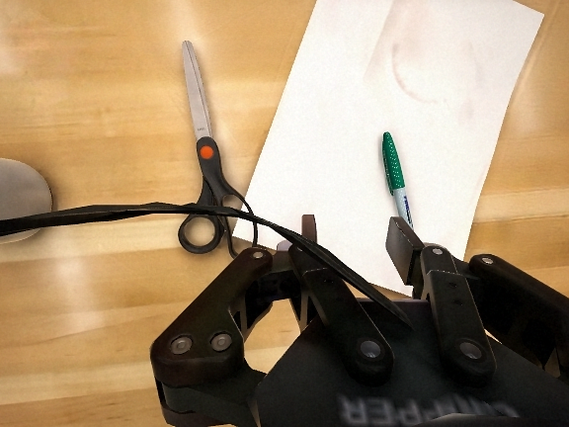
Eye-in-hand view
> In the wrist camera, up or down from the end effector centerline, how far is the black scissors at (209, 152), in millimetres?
Up: 24 millimeters.
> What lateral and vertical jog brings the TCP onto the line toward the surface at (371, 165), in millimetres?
Right: 38 millimeters, then up: 8 millimeters.
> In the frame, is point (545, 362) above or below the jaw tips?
Below.
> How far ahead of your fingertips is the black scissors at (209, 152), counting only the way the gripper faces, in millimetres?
98 millimeters.
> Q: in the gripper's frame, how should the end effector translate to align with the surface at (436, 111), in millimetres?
Right: 100 millimeters, then up: 55 millimeters.
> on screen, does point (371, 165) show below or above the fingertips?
Above.
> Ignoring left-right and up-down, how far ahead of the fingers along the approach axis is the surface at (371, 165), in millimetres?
114 millimeters.
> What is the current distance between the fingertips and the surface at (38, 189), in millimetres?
254 millimeters.
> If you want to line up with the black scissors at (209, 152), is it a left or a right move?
Left.
